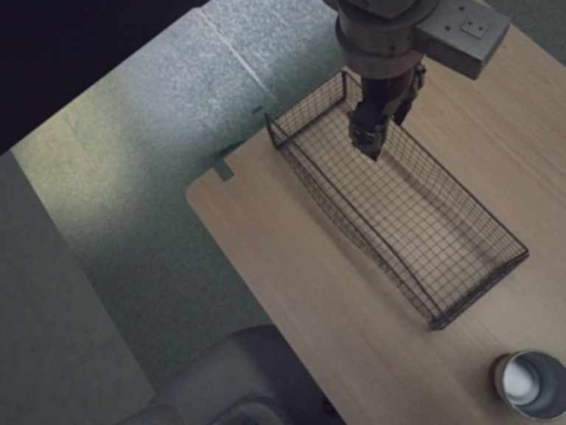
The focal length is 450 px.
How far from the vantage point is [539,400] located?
0.57 m

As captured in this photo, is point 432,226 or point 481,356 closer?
point 481,356

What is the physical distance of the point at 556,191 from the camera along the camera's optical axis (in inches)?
25.80

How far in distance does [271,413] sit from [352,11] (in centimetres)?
82.5

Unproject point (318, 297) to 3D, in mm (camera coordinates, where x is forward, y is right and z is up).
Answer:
(668, 53, -125)

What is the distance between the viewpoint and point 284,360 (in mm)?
1031

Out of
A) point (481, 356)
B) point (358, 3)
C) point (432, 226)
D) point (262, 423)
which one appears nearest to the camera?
point (358, 3)

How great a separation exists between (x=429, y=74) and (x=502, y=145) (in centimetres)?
16.4

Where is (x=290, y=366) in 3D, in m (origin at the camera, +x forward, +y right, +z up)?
(1.025, 0.016, -0.347)

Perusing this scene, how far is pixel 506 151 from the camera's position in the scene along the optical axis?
0.68m

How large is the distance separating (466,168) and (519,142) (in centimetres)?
8.8

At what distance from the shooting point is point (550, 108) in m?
0.69

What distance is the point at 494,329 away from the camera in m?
0.62

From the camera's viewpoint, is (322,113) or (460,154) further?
(322,113)

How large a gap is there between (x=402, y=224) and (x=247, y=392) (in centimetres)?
57.5

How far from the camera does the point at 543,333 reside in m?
0.61

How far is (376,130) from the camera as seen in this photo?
17.57 inches
